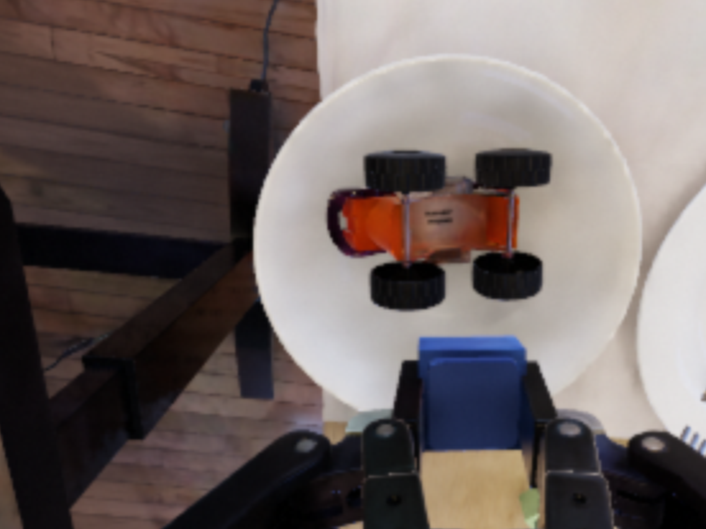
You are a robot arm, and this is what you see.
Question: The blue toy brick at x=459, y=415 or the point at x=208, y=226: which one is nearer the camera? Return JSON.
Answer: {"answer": "blue toy brick at x=459, y=415"}

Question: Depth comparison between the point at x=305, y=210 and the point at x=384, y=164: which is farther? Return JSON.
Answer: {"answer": "point at x=305, y=210"}

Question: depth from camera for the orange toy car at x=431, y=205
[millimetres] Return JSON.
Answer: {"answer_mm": 203}

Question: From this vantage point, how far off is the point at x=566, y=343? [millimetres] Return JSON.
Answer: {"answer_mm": 204}

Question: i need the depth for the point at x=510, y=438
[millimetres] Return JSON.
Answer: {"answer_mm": 147}

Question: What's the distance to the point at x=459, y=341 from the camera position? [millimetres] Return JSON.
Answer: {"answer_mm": 163}

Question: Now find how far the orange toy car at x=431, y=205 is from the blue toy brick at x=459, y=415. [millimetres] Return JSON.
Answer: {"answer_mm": 86}

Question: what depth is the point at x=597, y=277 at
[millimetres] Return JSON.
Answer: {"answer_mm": 197}

